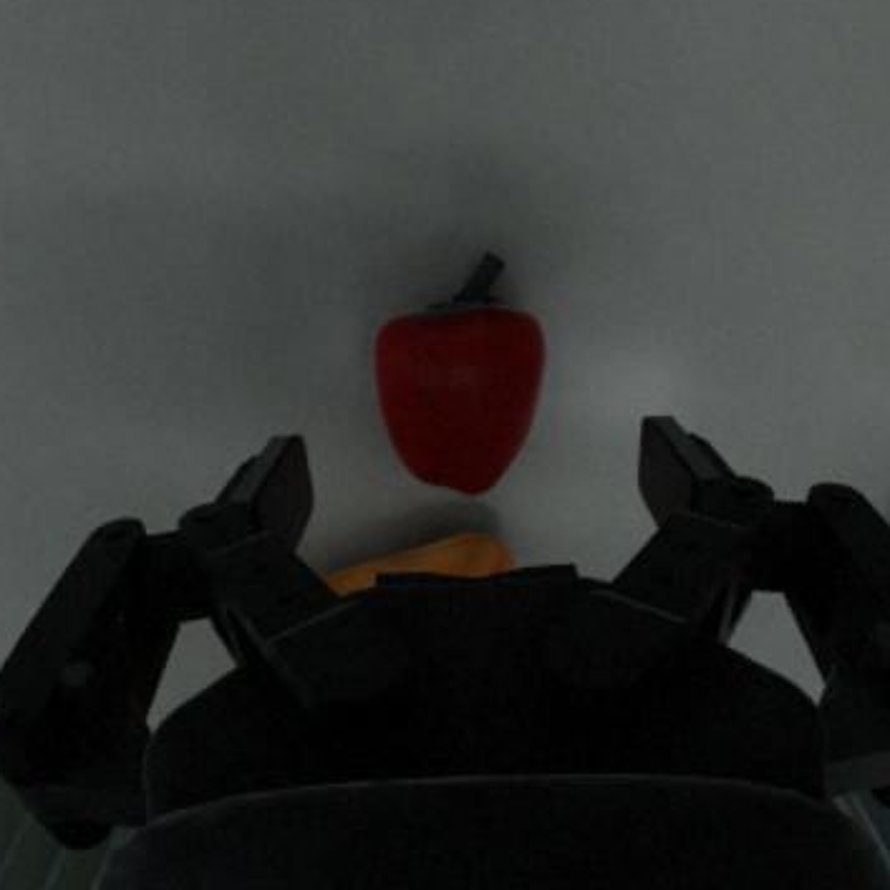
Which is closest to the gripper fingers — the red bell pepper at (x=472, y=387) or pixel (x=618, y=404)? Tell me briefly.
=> The red bell pepper at (x=472, y=387) is nearest.
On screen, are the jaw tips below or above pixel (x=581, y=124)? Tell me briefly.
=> The jaw tips appear below pixel (x=581, y=124) in the camera image.
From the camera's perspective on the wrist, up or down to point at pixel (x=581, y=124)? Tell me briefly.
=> Up, in the image.
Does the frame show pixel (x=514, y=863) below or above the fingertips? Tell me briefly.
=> In the frame, pixel (x=514, y=863) is below the fingertips.
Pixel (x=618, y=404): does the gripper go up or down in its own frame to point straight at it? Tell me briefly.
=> Go down.
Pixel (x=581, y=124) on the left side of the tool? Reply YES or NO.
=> NO
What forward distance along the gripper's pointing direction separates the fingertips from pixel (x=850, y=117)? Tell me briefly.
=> 10.5 cm ahead.
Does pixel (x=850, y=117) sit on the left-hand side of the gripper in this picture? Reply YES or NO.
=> NO
